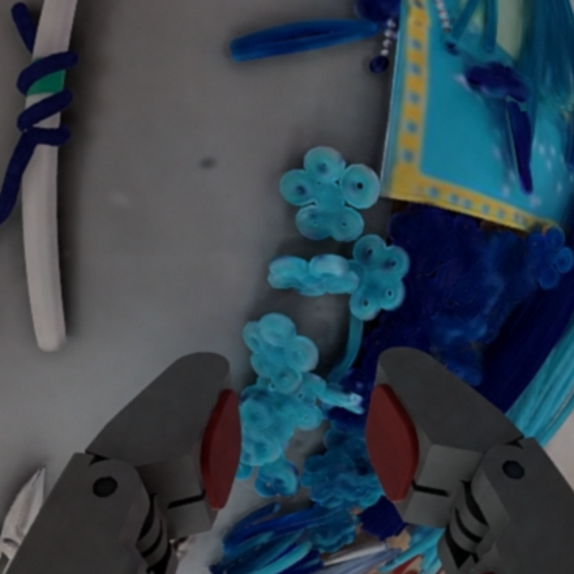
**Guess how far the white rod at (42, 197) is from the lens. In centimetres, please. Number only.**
9.6

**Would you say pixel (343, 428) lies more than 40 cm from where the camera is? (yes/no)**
No.

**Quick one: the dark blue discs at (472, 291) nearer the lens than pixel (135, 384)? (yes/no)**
No.

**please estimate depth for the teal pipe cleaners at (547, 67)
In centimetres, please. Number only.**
13.9

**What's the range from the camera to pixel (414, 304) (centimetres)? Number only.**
17.2

